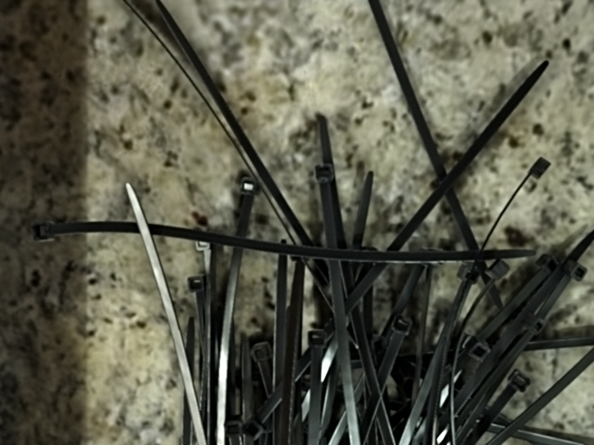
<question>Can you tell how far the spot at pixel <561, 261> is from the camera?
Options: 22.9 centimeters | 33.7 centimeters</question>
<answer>22.9 centimeters</answer>
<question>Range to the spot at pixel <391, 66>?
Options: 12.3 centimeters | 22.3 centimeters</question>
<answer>22.3 centimeters</answer>
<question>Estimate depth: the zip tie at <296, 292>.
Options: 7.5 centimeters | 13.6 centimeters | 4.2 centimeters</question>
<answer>13.6 centimeters</answer>
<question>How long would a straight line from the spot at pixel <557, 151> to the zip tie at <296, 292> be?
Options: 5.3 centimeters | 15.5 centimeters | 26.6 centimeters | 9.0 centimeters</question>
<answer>15.5 centimeters</answer>
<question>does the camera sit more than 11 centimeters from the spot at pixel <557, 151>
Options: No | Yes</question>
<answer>Yes</answer>
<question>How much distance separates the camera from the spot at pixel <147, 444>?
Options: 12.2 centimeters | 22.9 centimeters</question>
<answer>22.9 centimeters</answer>
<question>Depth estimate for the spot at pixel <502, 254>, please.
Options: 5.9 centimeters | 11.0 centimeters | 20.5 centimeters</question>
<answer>20.5 centimeters</answer>
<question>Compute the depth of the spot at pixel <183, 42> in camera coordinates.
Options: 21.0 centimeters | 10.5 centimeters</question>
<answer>21.0 centimeters</answer>
